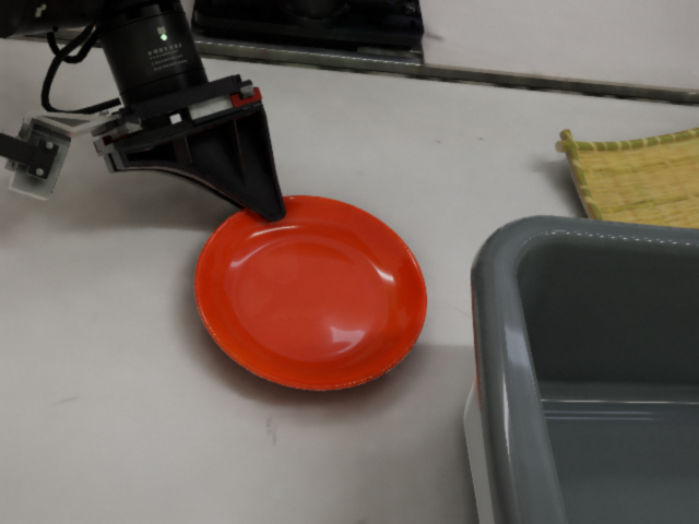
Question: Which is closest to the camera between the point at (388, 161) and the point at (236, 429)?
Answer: The point at (236, 429).

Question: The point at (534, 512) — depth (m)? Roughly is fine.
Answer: Roughly 0.31 m.

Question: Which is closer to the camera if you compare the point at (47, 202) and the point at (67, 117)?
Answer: The point at (67, 117).

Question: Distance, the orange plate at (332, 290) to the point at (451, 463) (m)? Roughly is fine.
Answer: Roughly 0.14 m.

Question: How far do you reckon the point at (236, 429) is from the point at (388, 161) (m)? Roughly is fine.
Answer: Roughly 0.26 m.

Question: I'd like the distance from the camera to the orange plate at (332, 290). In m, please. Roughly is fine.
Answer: Roughly 0.53 m.

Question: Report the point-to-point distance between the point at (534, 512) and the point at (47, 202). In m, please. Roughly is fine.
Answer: Roughly 0.40 m.

